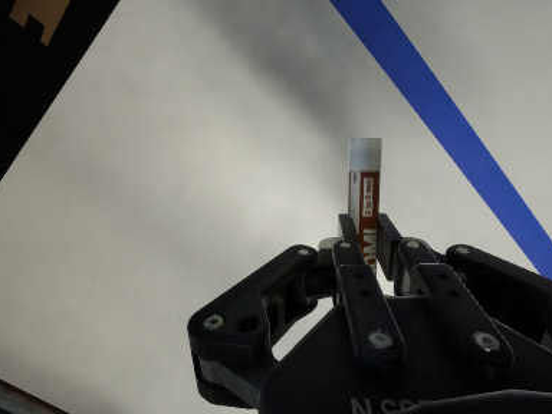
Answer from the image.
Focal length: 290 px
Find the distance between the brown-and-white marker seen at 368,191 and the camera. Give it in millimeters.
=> It's 150 millimeters away.
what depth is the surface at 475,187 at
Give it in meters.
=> Depth: 0.220 meters.
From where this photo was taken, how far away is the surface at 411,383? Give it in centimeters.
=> That's 6.4 centimeters.
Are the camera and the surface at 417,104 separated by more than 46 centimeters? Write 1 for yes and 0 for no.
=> 0
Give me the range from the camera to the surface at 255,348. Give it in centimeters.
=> Its depth is about 7.9 centimeters.
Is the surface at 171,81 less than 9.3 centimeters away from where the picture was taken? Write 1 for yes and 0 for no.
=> 0
